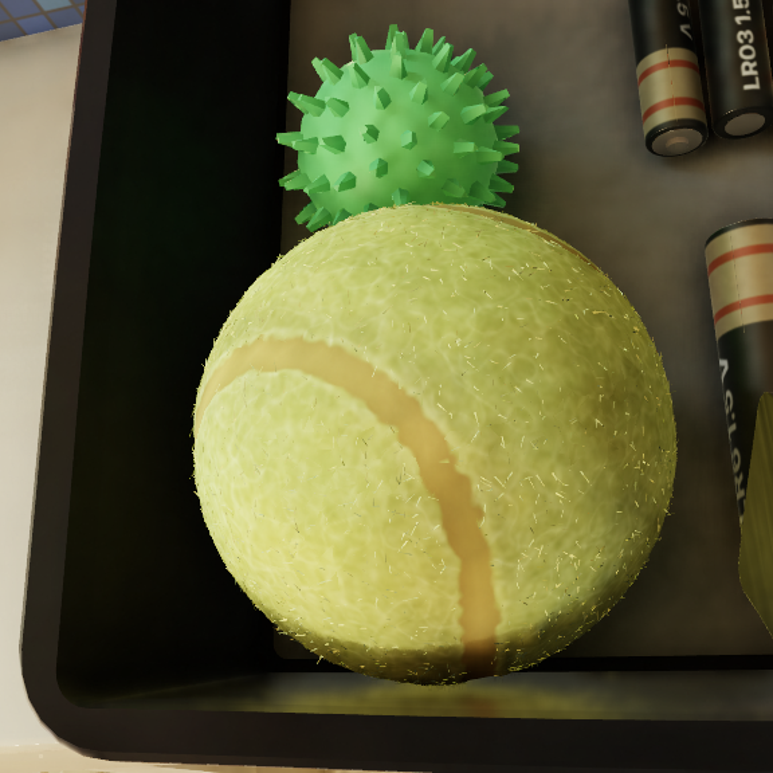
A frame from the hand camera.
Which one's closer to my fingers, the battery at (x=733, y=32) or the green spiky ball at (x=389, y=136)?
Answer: Of the battery at (x=733, y=32) and the green spiky ball at (x=389, y=136), the manipulator's fingertips sit nearer to the green spiky ball.
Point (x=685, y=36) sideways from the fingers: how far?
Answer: The left/right gap between the gripper fingers and point (x=685, y=36) measures 57mm right.
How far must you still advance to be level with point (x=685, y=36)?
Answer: The remaining forward travel before the fingers are even with point (x=685, y=36) is 86mm.
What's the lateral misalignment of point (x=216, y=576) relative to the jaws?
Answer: To be in line with point (x=216, y=576), the fingertips should slide 21mm left.
